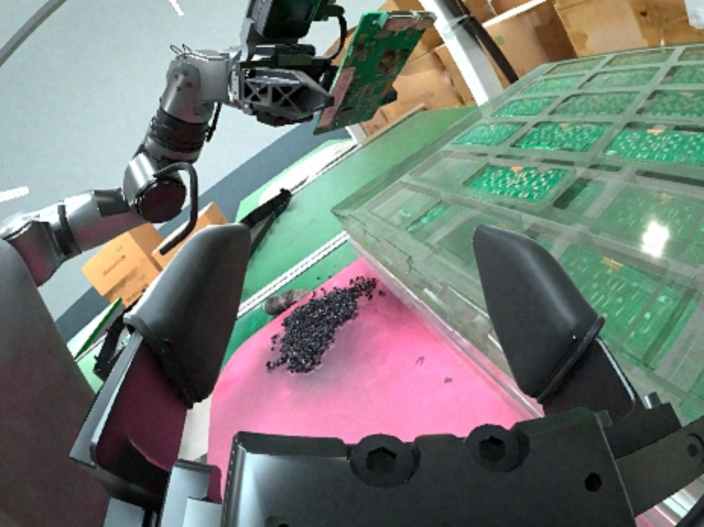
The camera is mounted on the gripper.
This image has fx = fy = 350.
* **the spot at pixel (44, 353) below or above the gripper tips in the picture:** below
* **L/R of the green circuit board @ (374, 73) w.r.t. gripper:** right
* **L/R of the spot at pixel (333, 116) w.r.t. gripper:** left
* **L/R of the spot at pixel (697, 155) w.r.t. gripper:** right
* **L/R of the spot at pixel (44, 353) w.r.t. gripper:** left
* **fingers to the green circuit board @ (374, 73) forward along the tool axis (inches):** 4
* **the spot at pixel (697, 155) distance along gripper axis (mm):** 53
